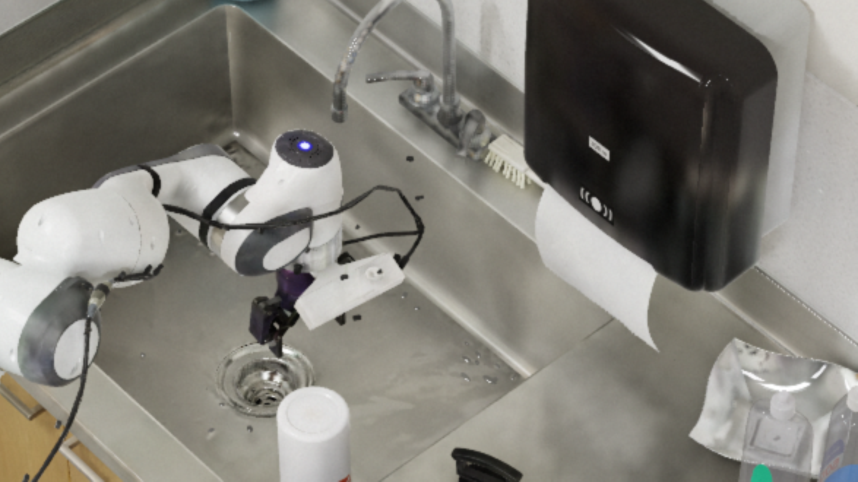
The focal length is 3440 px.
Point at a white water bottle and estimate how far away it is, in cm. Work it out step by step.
Location: (303, 417)
Endpoints: (277, 436), (350, 433)
Apparent span = √((350 - 277)² + (436 - 433)²) = 73 px
Actual span ≈ 9.1 cm
Depth = focal length · actual span / apparent span = 3440 · 9.1 / 73 = 428.8 cm
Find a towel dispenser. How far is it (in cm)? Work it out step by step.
Location: (671, 62)
Endpoints: (524, 77), (800, 106)
Apparent span = √((800 - 524)² + (106 - 77)²) = 278 px
Actual span ≈ 33.2 cm
Depth = focal length · actual span / apparent span = 3440 · 33.2 / 278 = 410.8 cm
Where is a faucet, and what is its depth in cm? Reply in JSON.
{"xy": [436, 107], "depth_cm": 461.2}
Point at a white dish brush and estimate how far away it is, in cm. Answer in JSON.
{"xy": [507, 151], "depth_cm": 453.0}
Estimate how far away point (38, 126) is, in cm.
466.5
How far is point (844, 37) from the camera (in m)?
3.919
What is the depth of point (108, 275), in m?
3.750
